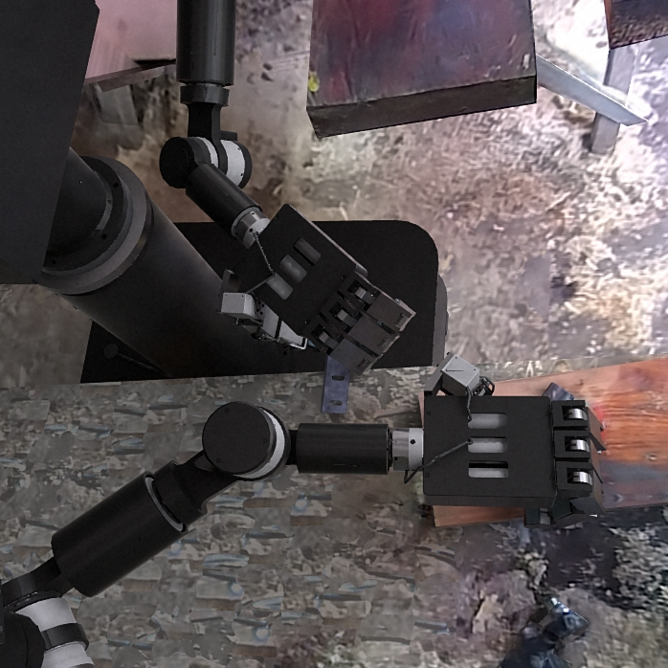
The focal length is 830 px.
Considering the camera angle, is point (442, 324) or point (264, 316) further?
point (442, 324)

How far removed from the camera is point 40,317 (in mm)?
2028

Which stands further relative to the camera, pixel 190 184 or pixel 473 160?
pixel 473 160

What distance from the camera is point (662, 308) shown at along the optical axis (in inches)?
67.38

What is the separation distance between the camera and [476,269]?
182.7 centimetres

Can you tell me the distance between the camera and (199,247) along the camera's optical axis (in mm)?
1533

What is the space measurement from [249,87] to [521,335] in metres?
0.955

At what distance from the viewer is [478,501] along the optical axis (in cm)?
77.7

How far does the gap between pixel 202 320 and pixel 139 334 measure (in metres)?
0.091

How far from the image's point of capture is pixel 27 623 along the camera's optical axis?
2.337 ft

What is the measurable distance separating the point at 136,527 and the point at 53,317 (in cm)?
137.8

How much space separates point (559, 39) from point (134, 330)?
1.413 metres

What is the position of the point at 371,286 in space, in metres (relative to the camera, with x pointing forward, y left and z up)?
(0.875, -0.040, 0.050)

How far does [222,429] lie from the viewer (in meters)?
0.741

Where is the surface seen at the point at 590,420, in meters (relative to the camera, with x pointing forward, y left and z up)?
(0.797, -0.245, -0.083)

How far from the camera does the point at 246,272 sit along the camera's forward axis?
3.096 ft

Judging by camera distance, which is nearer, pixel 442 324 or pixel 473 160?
pixel 442 324
